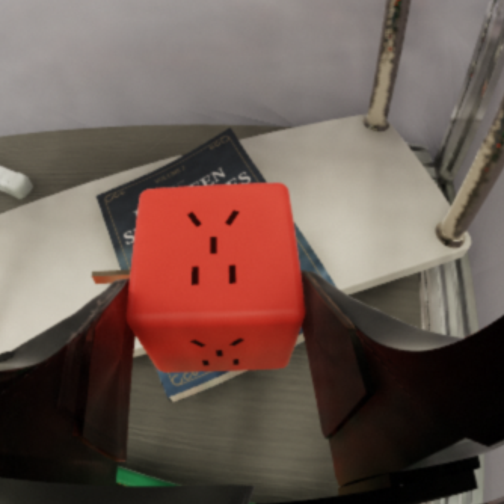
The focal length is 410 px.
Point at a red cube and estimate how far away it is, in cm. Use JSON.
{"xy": [231, 249], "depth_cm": 14.2}
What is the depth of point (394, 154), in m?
0.390
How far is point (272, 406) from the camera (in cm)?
34.7
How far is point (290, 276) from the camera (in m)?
0.136
